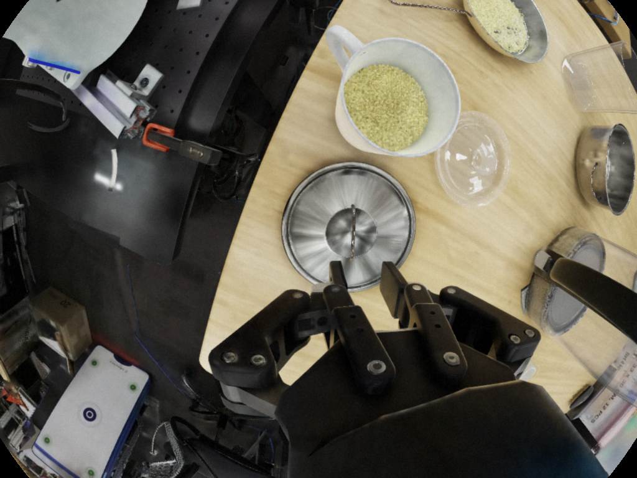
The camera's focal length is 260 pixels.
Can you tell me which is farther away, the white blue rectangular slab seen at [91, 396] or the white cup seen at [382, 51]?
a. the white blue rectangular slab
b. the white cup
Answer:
a.
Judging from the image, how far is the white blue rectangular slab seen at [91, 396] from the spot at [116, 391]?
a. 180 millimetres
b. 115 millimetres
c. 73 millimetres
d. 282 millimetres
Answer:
a.
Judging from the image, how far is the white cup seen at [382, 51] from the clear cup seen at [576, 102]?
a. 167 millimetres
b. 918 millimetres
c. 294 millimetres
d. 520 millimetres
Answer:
c.
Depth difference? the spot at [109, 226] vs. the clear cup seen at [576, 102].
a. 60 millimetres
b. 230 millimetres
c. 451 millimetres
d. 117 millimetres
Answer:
d.
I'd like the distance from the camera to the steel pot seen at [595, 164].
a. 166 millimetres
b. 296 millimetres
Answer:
a.
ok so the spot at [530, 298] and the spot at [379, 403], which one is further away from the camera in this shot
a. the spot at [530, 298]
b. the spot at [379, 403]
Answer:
a.
